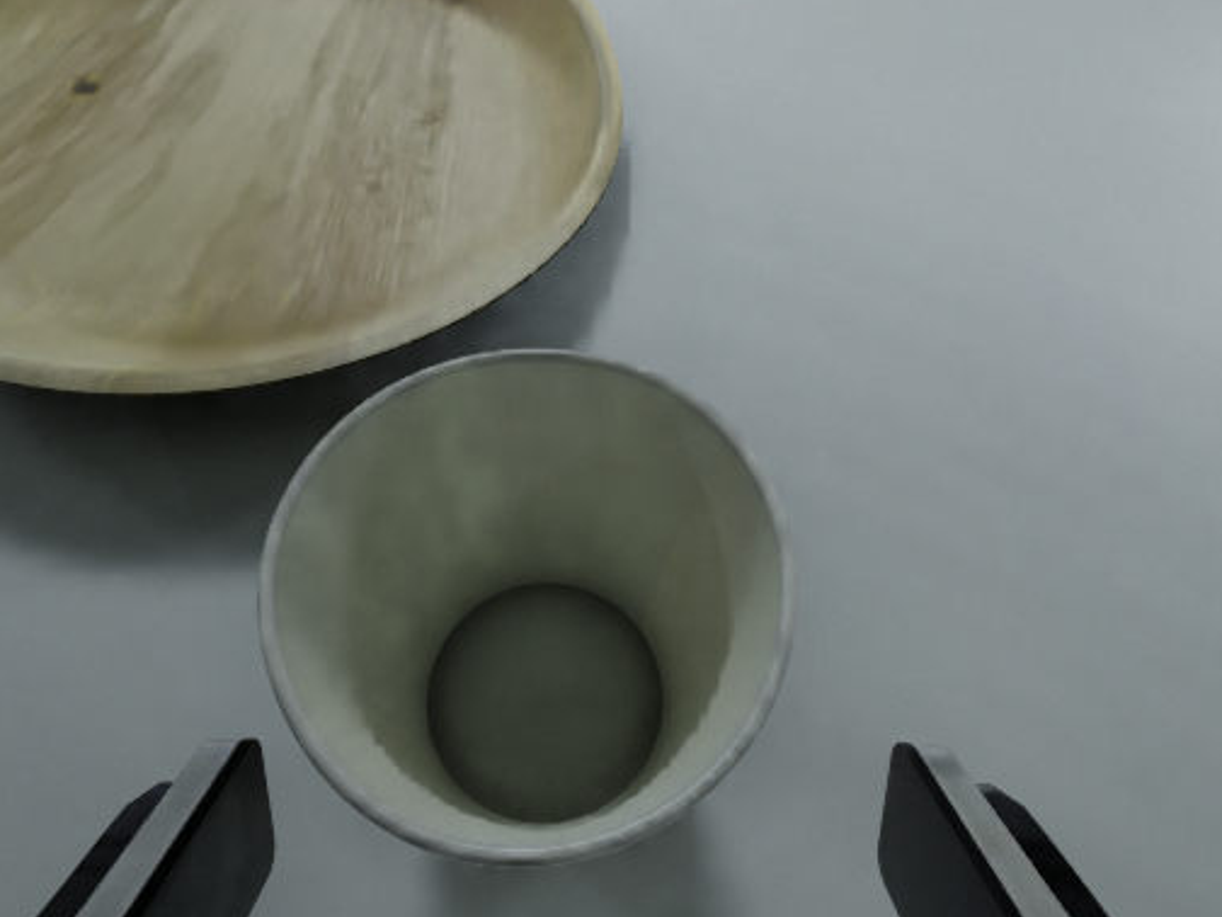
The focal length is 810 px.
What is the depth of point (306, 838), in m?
0.18
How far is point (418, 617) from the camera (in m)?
0.18
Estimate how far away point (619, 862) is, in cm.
18.0
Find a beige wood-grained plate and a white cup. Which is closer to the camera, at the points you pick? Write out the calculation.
Beige wood-grained plate: pixel (112, 88), depth: about 30.1 cm
White cup: pixel (512, 513), depth: about 17.6 cm
Compare the depths: 17.6 < 30.1
Answer: white cup
